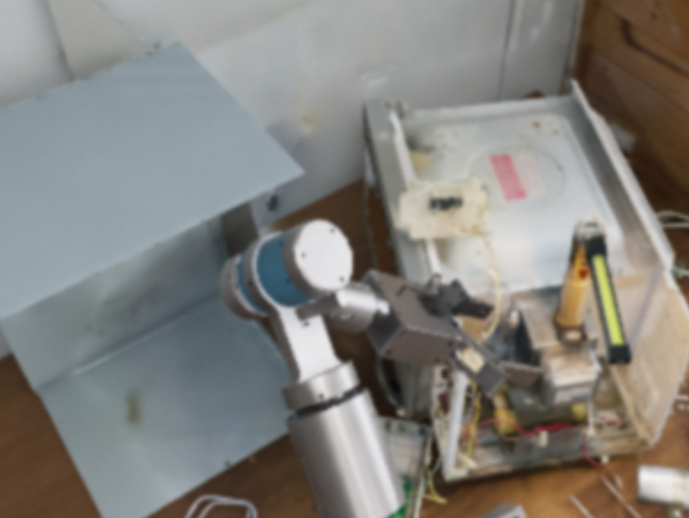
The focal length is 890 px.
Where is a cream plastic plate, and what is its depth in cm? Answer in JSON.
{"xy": [449, 198], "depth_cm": 112.6}
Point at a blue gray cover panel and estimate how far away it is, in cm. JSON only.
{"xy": [106, 289], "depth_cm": 129.0}
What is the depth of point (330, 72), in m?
1.46
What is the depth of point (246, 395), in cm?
132.5
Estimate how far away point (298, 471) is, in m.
1.25
